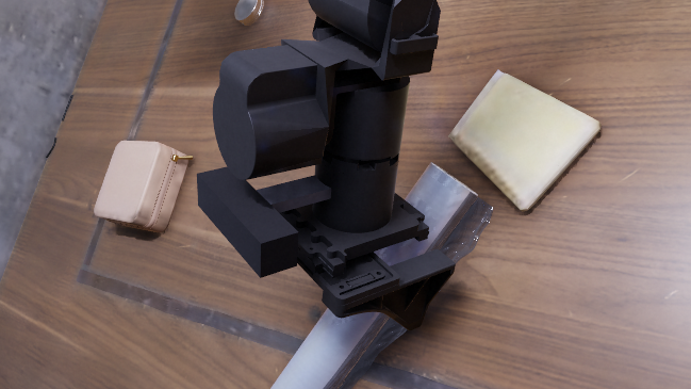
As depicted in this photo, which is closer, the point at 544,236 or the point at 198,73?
the point at 544,236

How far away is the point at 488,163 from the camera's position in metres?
0.523

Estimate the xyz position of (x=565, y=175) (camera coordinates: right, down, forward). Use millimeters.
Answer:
(165, -14, 492)

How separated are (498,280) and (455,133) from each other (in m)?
0.134

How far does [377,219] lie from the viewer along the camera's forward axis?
1.488 feet

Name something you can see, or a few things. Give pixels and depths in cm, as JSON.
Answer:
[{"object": "pink jewelry box", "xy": [133, 178], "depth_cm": 78.6}, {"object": "small silver round tin", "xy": [251, 1], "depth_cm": 81.2}, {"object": "yellow sponge", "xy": [530, 139], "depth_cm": 50.5}]

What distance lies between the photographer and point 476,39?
0.588 metres

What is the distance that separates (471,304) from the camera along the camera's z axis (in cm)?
50.7

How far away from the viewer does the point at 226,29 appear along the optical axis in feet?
2.796

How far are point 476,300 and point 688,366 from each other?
6.07 inches

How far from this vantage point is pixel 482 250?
1.691 feet

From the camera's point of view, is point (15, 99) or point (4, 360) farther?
point (15, 99)

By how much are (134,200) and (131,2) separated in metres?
0.424

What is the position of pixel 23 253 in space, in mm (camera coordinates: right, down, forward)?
(-480, 88, 1004)

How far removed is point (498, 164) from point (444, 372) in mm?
166

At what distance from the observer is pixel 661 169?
0.448 metres

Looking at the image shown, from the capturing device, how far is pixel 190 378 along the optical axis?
682 mm

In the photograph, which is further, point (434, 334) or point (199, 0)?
point (199, 0)
